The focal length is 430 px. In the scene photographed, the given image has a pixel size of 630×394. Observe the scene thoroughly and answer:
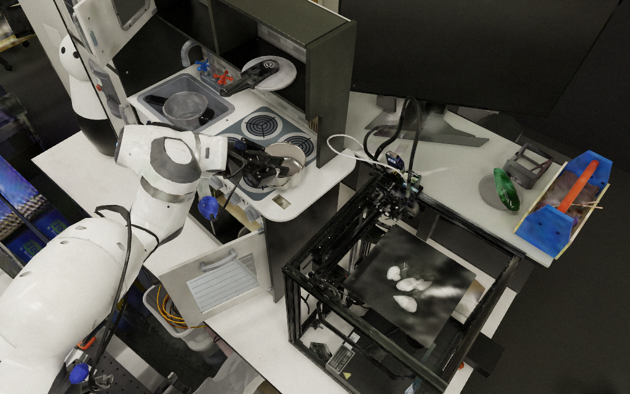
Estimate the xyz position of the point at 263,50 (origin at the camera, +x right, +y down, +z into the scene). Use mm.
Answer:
(-129, -366, 1074)

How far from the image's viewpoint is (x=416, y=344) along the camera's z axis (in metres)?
0.98

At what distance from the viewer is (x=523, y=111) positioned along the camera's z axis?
120.8cm

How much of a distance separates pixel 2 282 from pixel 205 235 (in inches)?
30.62

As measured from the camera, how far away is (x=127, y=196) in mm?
1704

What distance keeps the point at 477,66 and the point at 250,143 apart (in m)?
0.63

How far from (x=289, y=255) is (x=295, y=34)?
26.35 inches

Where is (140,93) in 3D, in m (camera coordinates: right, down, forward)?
(-0.522, -0.308, 1.284)

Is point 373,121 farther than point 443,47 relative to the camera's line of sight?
Yes

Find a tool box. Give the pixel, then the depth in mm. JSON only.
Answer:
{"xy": [591, 180], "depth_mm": 1085}

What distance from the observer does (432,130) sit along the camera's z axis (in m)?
1.27

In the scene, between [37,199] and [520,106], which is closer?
[520,106]

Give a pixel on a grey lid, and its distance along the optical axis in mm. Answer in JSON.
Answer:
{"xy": [263, 76], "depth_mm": 974}

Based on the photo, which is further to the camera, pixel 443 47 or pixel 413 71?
pixel 413 71

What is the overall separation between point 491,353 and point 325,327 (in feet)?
1.68

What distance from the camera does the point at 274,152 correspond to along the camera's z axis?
3.631 ft

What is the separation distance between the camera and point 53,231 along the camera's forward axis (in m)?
1.59

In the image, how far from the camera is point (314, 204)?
1214 millimetres

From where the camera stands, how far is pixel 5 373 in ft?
1.44
